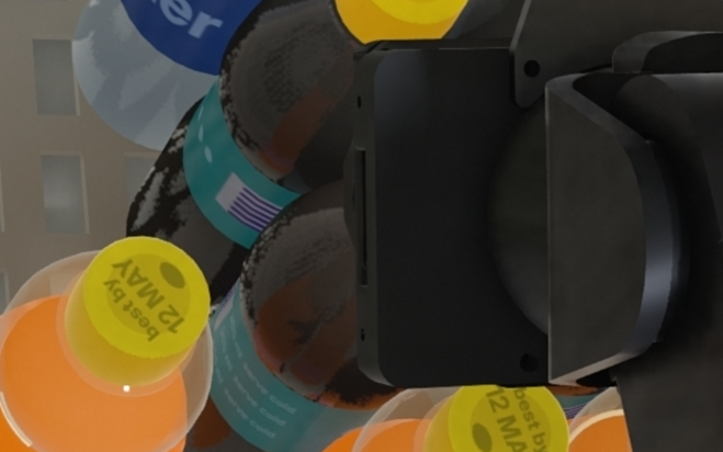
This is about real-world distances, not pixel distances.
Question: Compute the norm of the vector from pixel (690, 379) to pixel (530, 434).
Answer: 7.0 inches

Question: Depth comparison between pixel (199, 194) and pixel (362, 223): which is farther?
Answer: pixel (199, 194)

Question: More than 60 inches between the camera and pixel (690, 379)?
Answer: no

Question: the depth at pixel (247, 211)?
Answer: 37.5 inches

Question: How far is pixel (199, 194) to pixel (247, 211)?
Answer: 0.7 inches

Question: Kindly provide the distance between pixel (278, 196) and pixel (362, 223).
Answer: 6.2 inches

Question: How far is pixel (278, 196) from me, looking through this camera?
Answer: 37.0 inches

